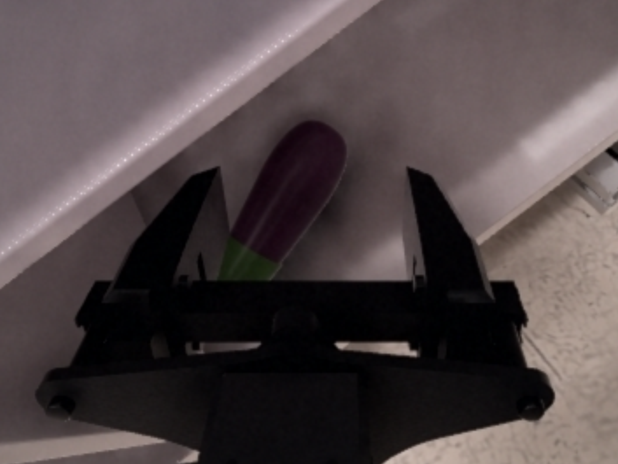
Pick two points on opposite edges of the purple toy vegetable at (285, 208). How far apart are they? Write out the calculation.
Actual size ≈ 2.6 cm
Edge pixels: (252, 189), (310, 223)
Apparent size = sqrt((310 - 252)^2 + (223 - 189)^2) = 67 px
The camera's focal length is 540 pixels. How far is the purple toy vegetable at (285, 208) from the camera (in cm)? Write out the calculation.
Depth = focal length * actual size / apparent size = 540 * 2.6 / 67 = 21.0 cm
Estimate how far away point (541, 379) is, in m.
0.10
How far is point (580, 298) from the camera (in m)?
0.29
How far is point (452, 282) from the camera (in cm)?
11.5
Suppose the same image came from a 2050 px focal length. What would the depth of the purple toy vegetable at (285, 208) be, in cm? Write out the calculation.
Depth = focal length * actual size / apparent size = 2050 * 2.6 / 67 = 79.6 cm
